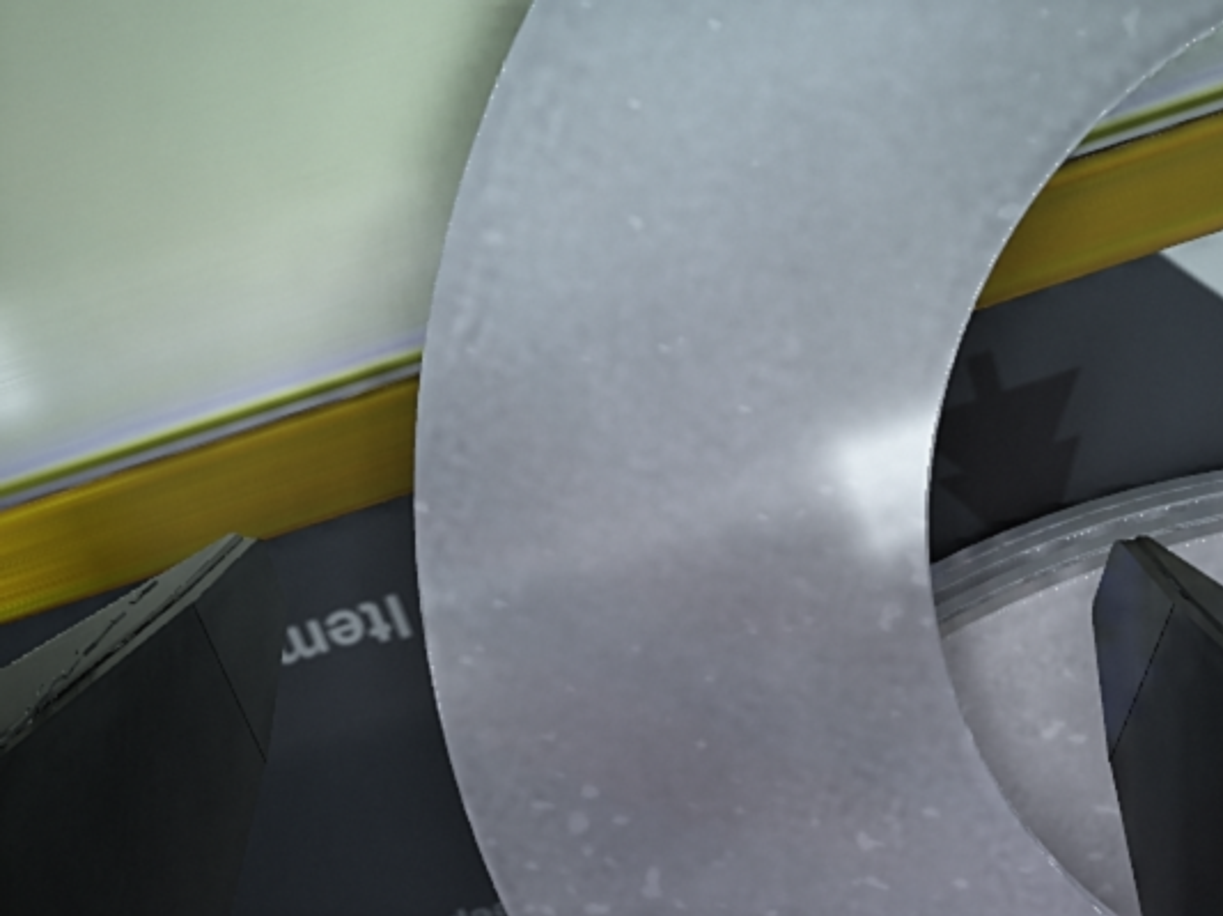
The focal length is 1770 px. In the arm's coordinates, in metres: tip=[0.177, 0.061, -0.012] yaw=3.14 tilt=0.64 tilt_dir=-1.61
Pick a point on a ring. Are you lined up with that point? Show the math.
Ring: at (1201, 517)
Going straight down, the gripper lands at: (684, 447)
Gap right in the picture ≈ 0.051 m
Gap up in the picture ≈ -0.009 m
Picture right, in the arm's axes = (cos(yaw), sin(yaw)) = (cos(3.14), sin(3.14)) = (-1.000, 0.002)
Picture up, in the arm's axes = (-sin(yaw), cos(yaw)) = (-0.002, -1.000)
Move = gap right × picture right + gap up × picture up = 0.051 × (-1.000, 0.002) + (-0.009) × (-0.002, -1.000) = (-0.051, 0.009) m
Target = tip + move = (0.177, 0.061) + (-0.051, 0.009) = (0.126, 0.070) m
Length of the move = √((-0.051)² + 0.009²) = 0.052 m
Lined up (within 0.02 m)? 0.052 ≥ 0.02, so no
